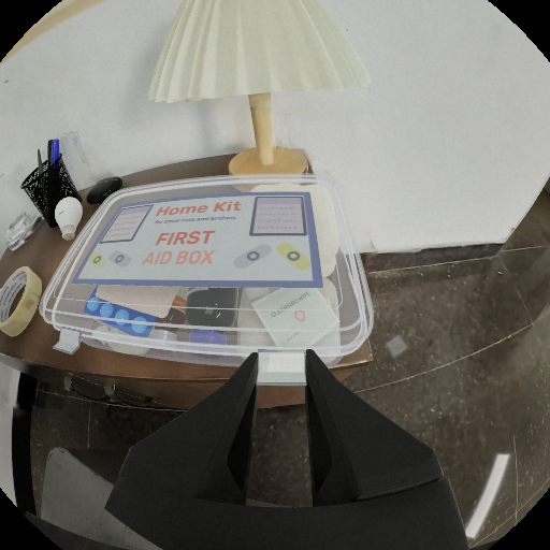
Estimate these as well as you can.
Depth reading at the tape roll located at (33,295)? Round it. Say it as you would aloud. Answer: Seven inches.
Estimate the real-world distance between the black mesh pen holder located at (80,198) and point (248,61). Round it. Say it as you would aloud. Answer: Fourteen inches.
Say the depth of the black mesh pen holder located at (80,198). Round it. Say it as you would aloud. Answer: Twelve inches.
